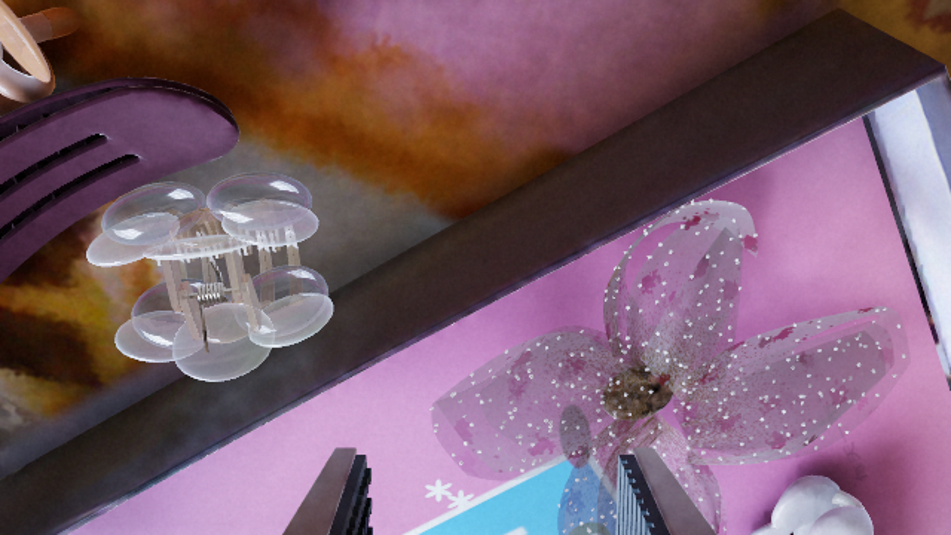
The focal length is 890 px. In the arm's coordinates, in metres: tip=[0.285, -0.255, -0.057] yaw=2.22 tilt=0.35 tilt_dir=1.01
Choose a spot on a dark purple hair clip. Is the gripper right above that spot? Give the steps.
Dark purple hair clip: pixel (134, 119)
Going straight down, the gripper lands at: (472, 389)
Gap right in the image ≈ -0.063 m
Gap up in the image ≈ 0.067 m
Image right, in the arm's axes = (cos(yaw), sin(yaw)) = (cos(2.22), sin(2.22)) = (-0.605, 0.797)
Image up, in the arm's axes = (-sin(yaw), cos(yaw)) = (-0.797, -0.605)
Move = gap right · image right + gap up · image up = -0.063 · (-0.605, 0.797) + 0.067 · (-0.797, -0.605) = (-0.015, -0.091) m
Goal = tip + move = (0.285, -0.255) + (-0.015, -0.091) = (0.270, -0.346) m
Length of the move = √((-0.015)² + (-0.091)²) = 0.092 m
Lined up (within 0.02 m)? 0.092 ≥ 0.02, so no
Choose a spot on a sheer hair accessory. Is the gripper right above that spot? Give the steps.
Sheer hair accessory: pixel (740, 404)
Going straight down, the gripper lands at: (472, 389)
Gap right in the image ≈ 0.066 m
Gap up in the image ≈ -0.011 m
Image right, in the arm's axes = (cos(yaw), sin(yaw)) = (cos(2.22), sin(2.22)) = (-0.605, 0.797)
Image up, in the arm's axes = (-sin(yaw), cos(yaw)) = (-0.797, -0.605)
Move = gap right · image right + gap up · image up = 0.066 · (-0.605, 0.797) + (-0.011) · (-0.797, -0.605) = (-0.031, 0.059) m
Goal = tip + move = (0.285, -0.255) + (-0.031, 0.059) = (0.254, -0.196) m
Length of the move = √((-0.031)² + 0.059²) = 0.067 m
Lined up (within 0.02 m)? 0.067 ≥ 0.02, so no
